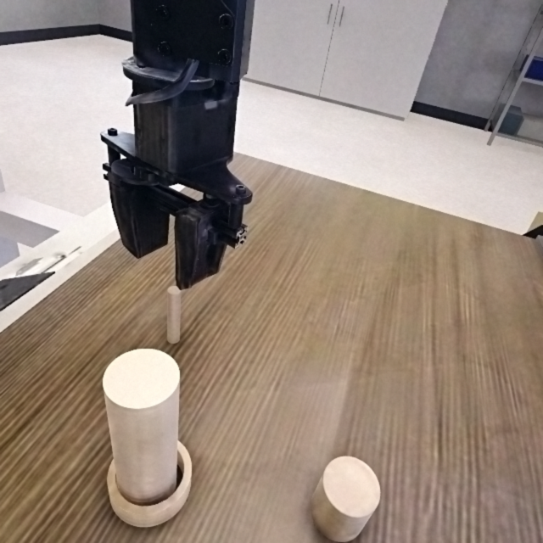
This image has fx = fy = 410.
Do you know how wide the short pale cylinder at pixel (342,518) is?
0.029 meters.
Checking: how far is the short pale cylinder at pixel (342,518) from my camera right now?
0.192 meters.
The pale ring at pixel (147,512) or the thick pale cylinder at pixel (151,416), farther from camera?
The pale ring.
